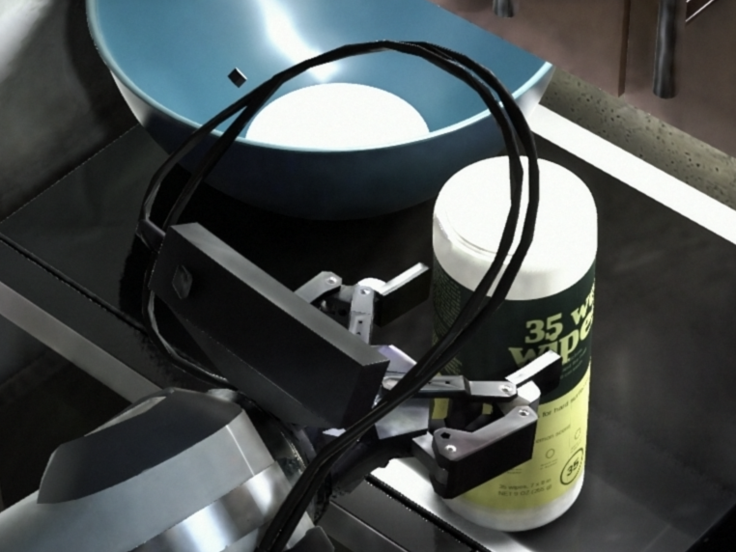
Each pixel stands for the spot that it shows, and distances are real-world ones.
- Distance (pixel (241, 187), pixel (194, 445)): 0.46 metres
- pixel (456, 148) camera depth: 1.58 metres
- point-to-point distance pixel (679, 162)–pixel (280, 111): 0.26 metres
